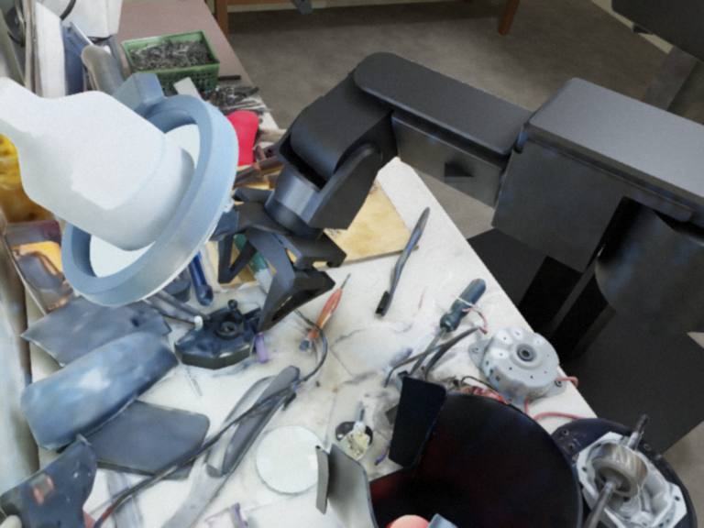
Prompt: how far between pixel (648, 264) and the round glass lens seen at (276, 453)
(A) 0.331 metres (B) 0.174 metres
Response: (A)

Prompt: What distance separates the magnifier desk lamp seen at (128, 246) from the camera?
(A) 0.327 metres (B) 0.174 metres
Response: (A)

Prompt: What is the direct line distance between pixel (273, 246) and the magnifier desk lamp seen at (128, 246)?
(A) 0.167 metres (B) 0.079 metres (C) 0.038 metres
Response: (A)

